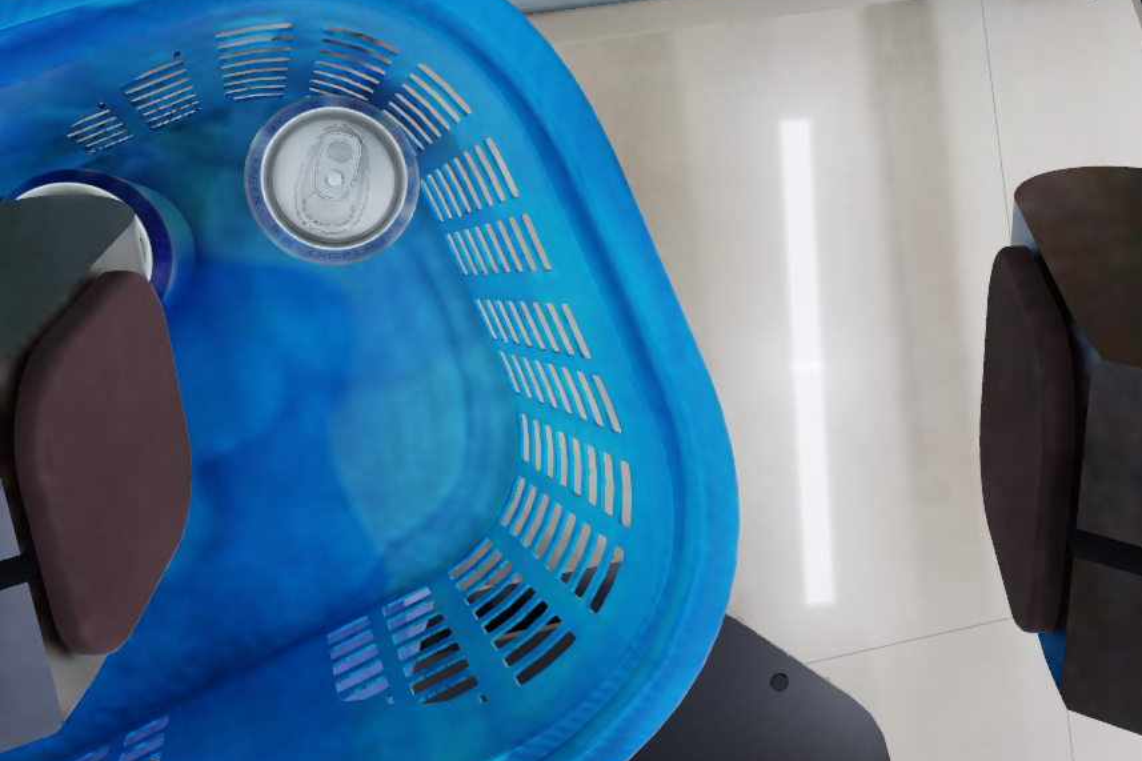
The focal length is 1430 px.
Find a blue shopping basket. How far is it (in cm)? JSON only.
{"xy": [335, 480], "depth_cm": 69.5}
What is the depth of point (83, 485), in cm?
12.1
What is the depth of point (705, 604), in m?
0.489
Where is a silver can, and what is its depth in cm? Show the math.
Position in the image: (324, 159)
Edge pixels: (269, 118), (393, 242)
Size in the image = √((393 − 269)² + (242 − 118)²) = 175 px
Real size ≈ 6.5 cm
Distance from the camera = focal length × real size / size in the image = 1430 × 6.5 / 175 = 53.1 cm
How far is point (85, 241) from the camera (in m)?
0.136
